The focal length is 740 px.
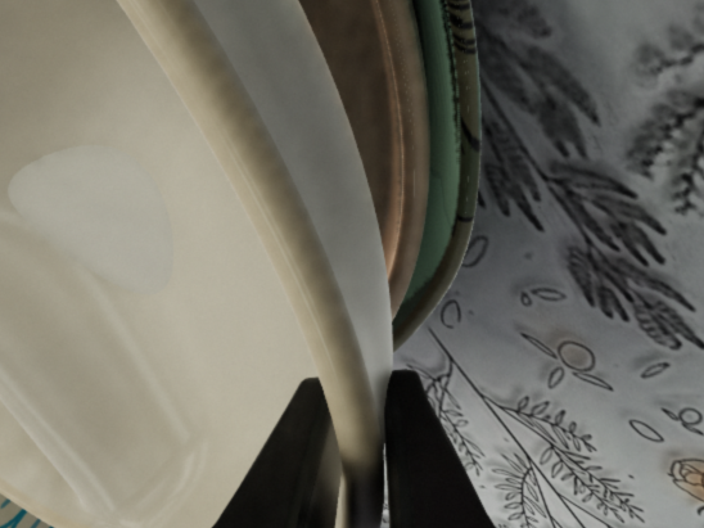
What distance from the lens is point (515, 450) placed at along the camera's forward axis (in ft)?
0.699

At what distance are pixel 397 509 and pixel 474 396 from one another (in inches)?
5.75

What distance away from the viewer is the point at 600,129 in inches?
5.27

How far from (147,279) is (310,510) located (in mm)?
79

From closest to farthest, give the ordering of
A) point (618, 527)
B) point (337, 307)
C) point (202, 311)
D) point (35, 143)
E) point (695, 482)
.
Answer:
point (337, 307)
point (35, 143)
point (202, 311)
point (695, 482)
point (618, 527)

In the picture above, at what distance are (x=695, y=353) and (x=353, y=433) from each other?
0.364 ft

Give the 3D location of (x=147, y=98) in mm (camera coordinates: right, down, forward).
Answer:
(-27, -22, 101)

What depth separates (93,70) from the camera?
0.097 meters

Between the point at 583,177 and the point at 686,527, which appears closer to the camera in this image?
the point at 583,177

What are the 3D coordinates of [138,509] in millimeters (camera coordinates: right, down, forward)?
(-49, 56, 172)

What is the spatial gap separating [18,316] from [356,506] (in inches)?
3.57

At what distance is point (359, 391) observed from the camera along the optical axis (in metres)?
0.067

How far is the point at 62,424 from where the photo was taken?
0.518 ft

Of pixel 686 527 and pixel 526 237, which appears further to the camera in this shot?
pixel 686 527

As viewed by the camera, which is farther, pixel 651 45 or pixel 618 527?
pixel 618 527

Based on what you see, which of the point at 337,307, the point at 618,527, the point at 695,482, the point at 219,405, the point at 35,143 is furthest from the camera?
the point at 618,527

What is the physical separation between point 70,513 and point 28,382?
0.165 feet

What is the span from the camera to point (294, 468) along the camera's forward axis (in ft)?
0.233

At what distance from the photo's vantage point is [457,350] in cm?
19.9

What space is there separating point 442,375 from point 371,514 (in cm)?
13.2

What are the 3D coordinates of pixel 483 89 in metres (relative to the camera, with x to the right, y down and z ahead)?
(0.026, -0.034, 0.143)

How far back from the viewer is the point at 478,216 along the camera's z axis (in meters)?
0.165

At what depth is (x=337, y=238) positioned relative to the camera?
65 millimetres
